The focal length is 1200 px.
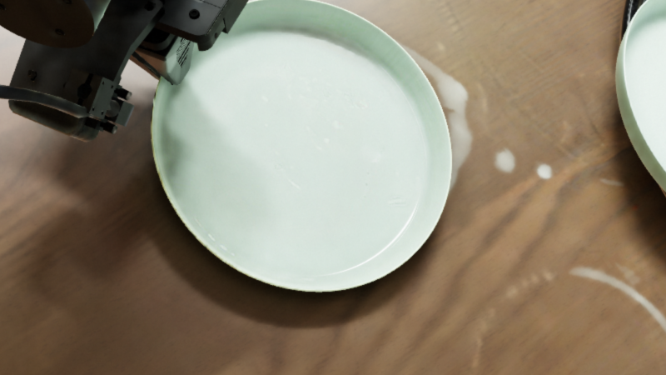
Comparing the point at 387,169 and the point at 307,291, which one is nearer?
the point at 307,291

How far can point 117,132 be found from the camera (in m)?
0.70

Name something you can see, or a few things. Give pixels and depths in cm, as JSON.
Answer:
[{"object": "pale green plate", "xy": [320, 107], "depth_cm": 74.1}]

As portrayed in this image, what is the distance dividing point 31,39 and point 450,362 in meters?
0.32

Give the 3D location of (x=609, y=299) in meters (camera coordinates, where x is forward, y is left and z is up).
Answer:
(0.761, -0.177, -0.072)

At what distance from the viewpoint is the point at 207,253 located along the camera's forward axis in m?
0.69

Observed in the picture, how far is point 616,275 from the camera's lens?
2.525ft

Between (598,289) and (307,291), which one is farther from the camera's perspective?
(598,289)

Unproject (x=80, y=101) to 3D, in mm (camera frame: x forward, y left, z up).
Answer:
(569, 118, 40)

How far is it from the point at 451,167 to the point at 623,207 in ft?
0.45

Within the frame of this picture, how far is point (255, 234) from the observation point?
70.1 centimetres

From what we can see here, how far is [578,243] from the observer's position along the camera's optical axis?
30.30 inches

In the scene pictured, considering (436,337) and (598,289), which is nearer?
(436,337)

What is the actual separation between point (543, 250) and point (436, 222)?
0.280 ft

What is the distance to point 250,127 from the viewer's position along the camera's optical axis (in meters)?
0.72

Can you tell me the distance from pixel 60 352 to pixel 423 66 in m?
0.30

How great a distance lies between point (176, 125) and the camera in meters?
0.71

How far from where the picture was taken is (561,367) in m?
0.73
